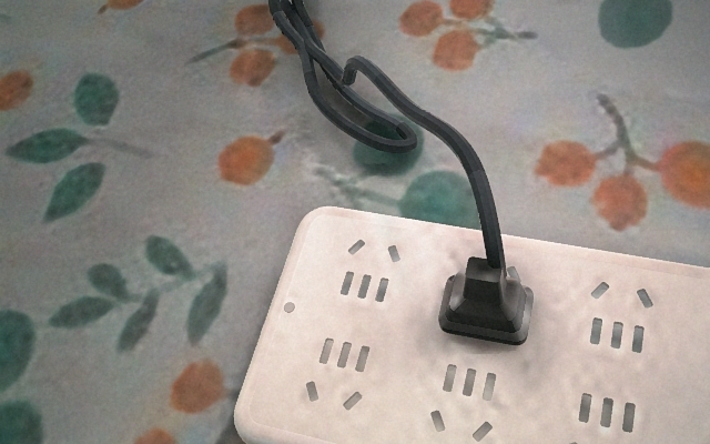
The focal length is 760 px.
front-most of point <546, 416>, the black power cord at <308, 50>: point <546, 416>
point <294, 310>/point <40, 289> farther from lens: point <40, 289>
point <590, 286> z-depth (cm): 25.2
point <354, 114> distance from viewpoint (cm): 34.2
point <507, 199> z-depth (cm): 30.8
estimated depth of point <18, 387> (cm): 30.4
